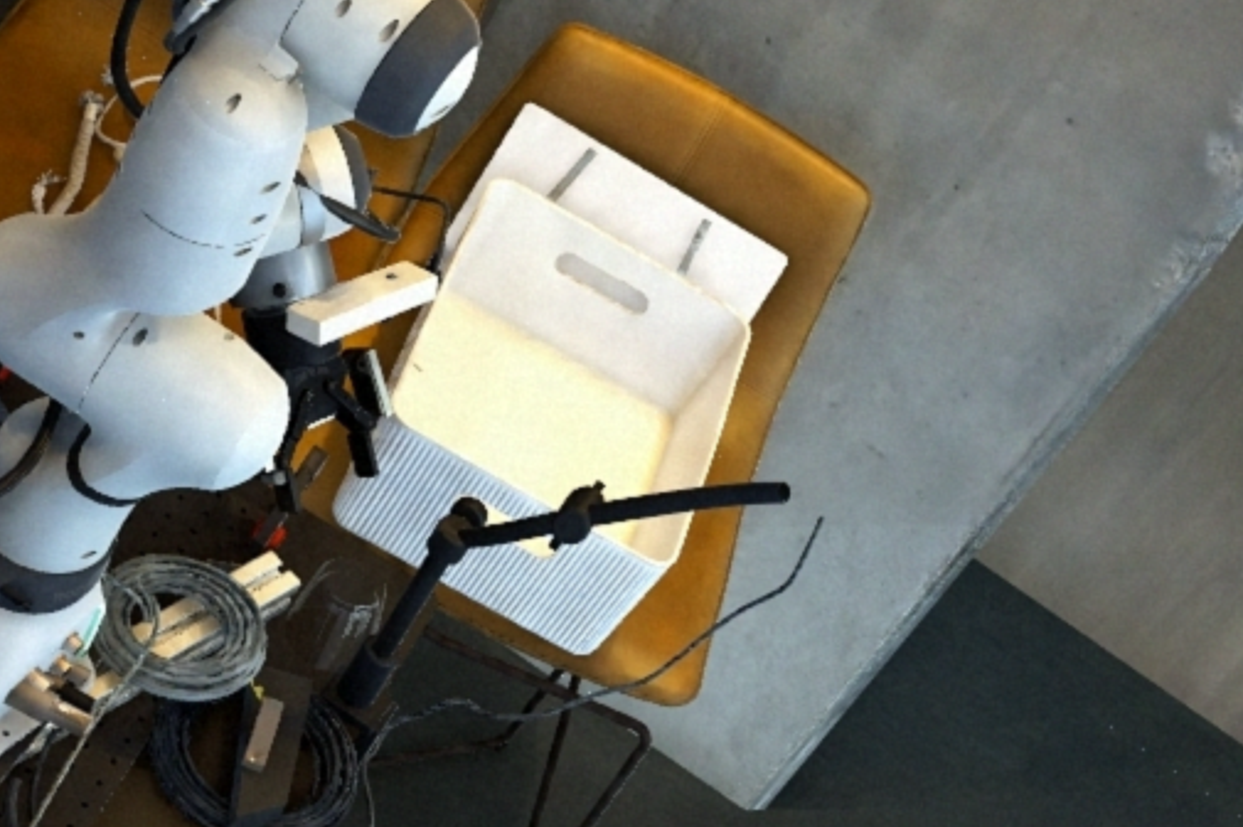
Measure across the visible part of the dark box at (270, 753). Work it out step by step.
Actual size ~ 4.8 cm
Edge pixels: (238, 746), (297, 759)
Size in the image = sqrt((297 - 238)**2 + (759 - 746)**2) = 60 px
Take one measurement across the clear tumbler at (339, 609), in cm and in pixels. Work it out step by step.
Actual size ~ 9.4 cm
Edge pixels: (303, 660), (371, 568)
Size in the image = sqrt((371 - 303)**2 + (660 - 568)**2) = 114 px
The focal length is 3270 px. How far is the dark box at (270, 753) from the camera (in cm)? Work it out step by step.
Distance from the camera = focal length * actual size / size in the image = 3270 * 4.8 / 60 = 261.6 cm
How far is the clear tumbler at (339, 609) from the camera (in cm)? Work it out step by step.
Distance from the camera = focal length * actual size / size in the image = 3270 * 9.4 / 114 = 269.6 cm
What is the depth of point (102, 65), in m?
3.206
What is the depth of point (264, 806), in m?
2.570
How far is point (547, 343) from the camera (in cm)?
322.1
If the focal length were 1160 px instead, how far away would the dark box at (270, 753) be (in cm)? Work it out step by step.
Distance from the camera = focal length * actual size / size in the image = 1160 * 4.8 / 60 = 92.8 cm
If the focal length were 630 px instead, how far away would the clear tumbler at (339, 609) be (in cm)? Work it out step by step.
Distance from the camera = focal length * actual size / size in the image = 630 * 9.4 / 114 = 51.9 cm
